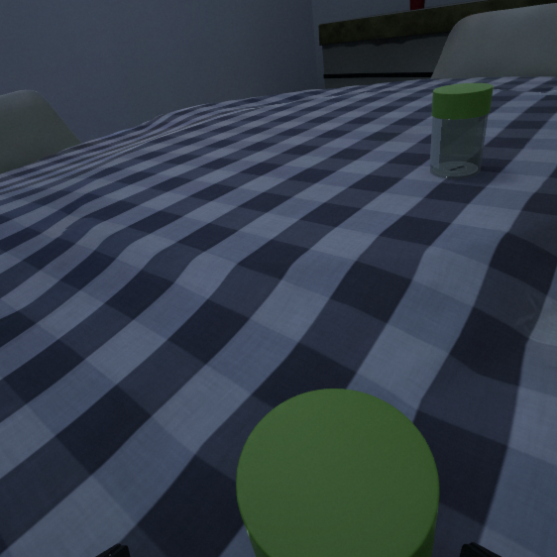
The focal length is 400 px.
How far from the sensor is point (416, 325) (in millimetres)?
240

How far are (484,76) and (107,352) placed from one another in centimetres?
118.9

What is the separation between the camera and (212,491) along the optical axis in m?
0.185

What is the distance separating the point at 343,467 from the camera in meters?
0.100

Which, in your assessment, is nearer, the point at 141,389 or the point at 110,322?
the point at 141,389

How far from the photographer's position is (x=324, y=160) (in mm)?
486

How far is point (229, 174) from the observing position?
0.486 meters

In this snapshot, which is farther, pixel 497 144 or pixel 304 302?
pixel 497 144

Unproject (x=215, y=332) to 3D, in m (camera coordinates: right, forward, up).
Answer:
(-0.041, 0.258, -0.035)

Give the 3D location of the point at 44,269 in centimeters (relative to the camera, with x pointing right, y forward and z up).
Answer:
(-22.0, 37.5, 0.9)

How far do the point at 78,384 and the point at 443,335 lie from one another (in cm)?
22.3

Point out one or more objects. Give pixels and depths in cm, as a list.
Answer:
- clear jar [465, 152]: 36.2 cm

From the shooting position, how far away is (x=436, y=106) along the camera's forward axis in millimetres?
357

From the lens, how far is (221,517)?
0.174m

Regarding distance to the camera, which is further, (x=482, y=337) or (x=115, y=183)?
(x=115, y=183)

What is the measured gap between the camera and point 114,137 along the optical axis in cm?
95.3

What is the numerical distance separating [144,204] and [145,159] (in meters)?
0.203

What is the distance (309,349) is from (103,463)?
0.399 feet
